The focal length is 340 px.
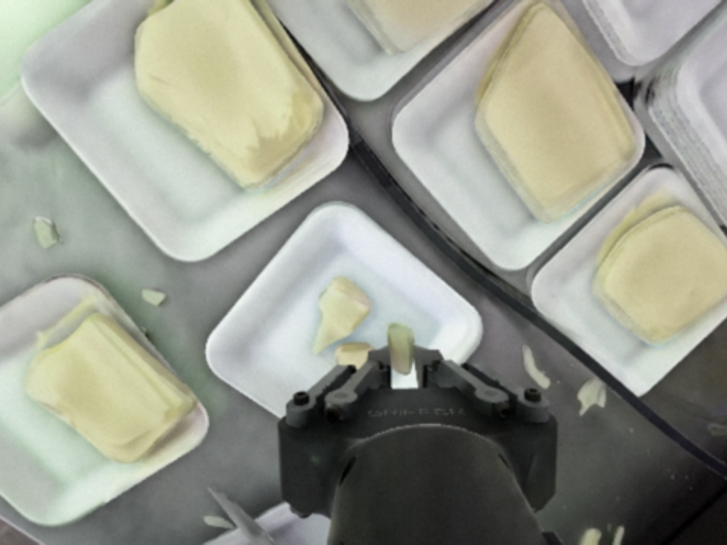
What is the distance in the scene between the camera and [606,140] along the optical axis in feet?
0.736

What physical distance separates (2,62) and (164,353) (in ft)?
0.664

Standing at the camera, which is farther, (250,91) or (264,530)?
(264,530)

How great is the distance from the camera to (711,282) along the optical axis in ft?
0.809

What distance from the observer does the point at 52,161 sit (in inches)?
9.26

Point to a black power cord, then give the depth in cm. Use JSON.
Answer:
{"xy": [417, 217], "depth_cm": 24.3}

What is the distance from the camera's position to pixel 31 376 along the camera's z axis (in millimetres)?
241

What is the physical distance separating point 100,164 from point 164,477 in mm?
231

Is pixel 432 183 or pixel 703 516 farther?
pixel 703 516

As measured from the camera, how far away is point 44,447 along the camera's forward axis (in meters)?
0.264

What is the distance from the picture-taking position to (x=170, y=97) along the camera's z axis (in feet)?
0.704

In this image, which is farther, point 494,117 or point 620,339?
point 620,339

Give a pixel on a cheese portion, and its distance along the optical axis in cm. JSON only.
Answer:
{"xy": [140, 403], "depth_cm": 23.9}

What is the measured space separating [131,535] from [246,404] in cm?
14.0

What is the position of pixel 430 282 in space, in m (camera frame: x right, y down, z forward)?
(0.049, 0.007, 0.241)

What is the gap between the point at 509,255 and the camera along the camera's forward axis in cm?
24.7

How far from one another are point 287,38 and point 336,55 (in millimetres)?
31

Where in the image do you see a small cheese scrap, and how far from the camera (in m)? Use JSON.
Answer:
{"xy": [405, 342], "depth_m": 0.223}

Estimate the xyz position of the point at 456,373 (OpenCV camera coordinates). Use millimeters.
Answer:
(38, 40, 136)

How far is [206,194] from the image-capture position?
238 mm
